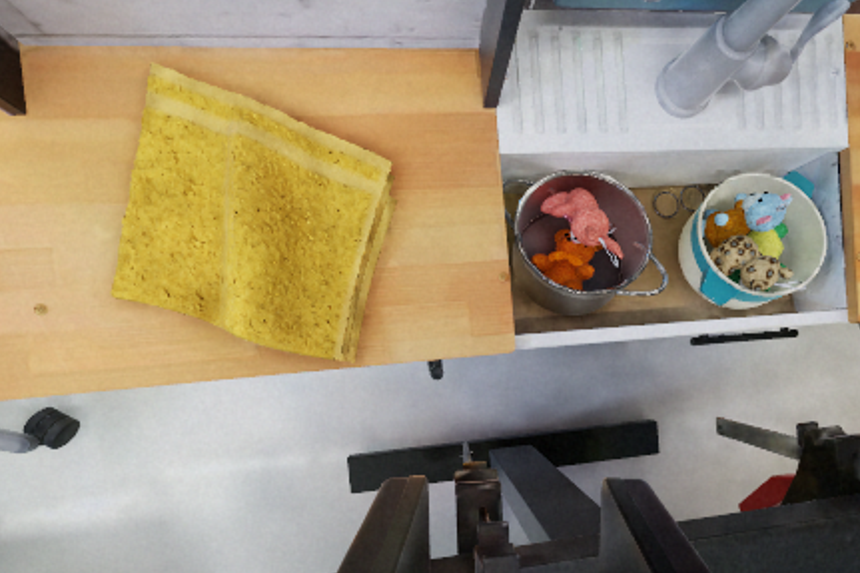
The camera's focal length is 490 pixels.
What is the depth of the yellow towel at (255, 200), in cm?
35.3
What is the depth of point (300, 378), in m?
0.93
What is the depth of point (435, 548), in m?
0.97
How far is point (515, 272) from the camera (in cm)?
48.4
